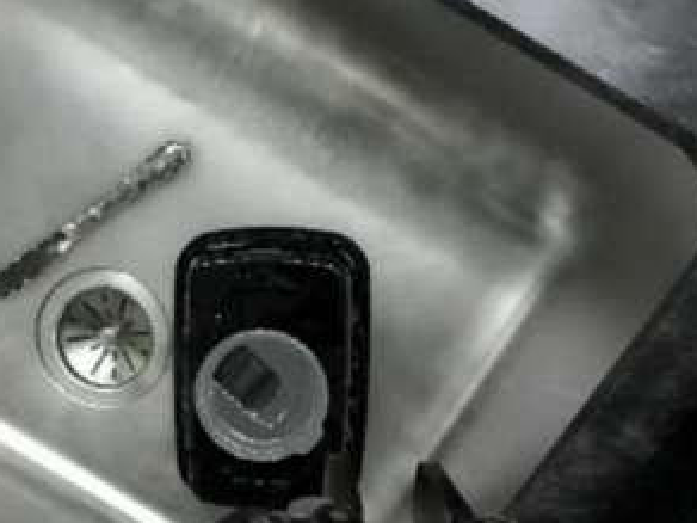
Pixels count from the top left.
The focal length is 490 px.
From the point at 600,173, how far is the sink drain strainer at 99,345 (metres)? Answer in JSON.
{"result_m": 0.386}
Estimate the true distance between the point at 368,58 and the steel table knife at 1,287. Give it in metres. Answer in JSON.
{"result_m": 0.327}
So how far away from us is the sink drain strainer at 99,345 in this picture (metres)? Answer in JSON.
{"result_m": 0.387}
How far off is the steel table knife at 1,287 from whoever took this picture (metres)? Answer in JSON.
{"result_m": 0.352}
